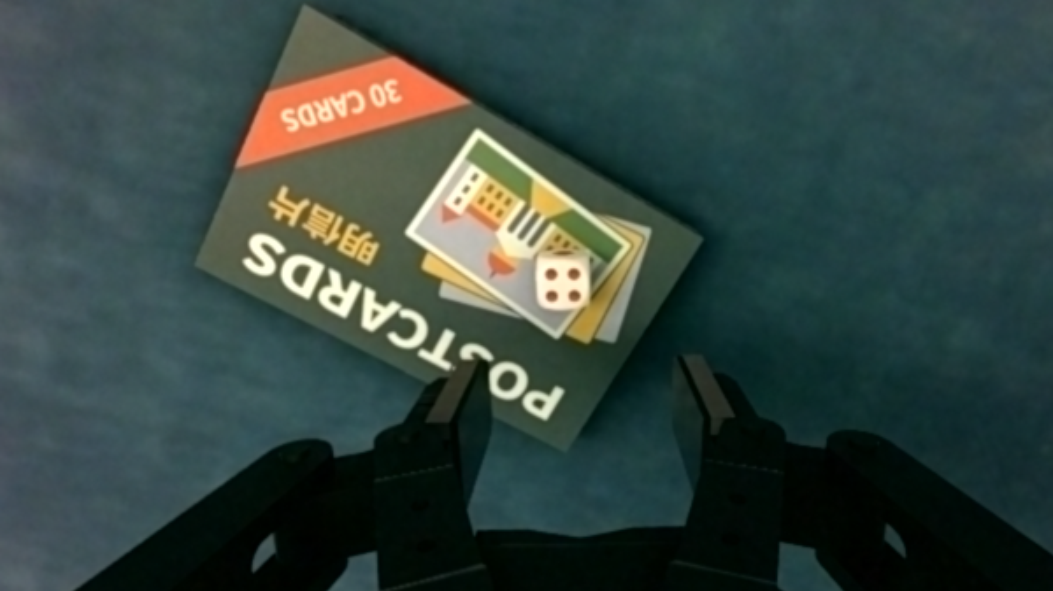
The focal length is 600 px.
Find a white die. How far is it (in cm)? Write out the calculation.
Pixel: (564, 286)
Endpoints: (562, 249), (562, 309)
Span in the image = 309 − 249 = 60 px
Physical span ≈ 2.0 cm
Depth = focal length × physical span ÷ span in the image = 600 × 2.0 ÷ 60 = 20.0 cm
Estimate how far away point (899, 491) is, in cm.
9.5
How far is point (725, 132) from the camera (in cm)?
21.0
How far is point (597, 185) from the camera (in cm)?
19.8
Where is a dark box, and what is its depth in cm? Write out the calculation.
Pixel: (430, 188)
Endpoints: (249, 134), (643, 332)
Span in the image = √((643 − 249)² + (332 − 134)²) = 441 px
Physical span ≈ 14.5 cm
Depth = focal length × physical span ÷ span in the image = 600 × 14.5 ÷ 441 = 19.7 cm
